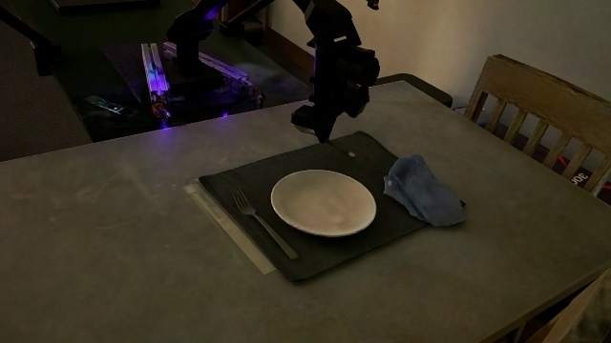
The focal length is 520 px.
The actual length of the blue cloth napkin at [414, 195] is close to 0.17 m.
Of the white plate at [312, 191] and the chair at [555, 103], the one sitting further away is the chair.
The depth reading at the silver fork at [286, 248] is 0.88 m.
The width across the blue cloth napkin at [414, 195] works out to 0.09 m.
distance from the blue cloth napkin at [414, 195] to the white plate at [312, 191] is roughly 0.20 m
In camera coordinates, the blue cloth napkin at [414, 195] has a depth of 1.02 m.
